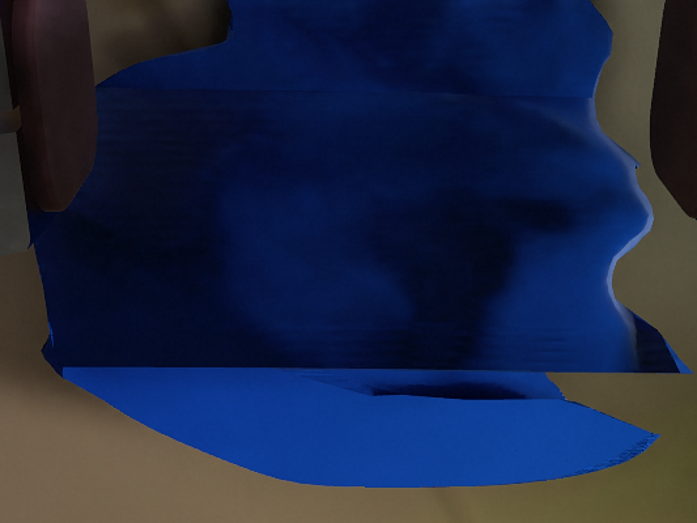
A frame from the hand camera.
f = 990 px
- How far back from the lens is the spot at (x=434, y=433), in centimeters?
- around 19 centimeters
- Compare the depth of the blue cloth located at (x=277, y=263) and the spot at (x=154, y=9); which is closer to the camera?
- the blue cloth located at (x=277, y=263)
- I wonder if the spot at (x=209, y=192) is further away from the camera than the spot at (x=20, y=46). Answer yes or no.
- yes
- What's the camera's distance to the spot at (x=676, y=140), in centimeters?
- around 13 centimeters
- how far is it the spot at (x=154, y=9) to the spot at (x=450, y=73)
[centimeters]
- around 7 centimeters
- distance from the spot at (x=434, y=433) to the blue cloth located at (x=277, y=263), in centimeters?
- around 5 centimeters
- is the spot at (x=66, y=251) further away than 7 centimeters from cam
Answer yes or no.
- yes
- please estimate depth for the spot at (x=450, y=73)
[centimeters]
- around 18 centimeters
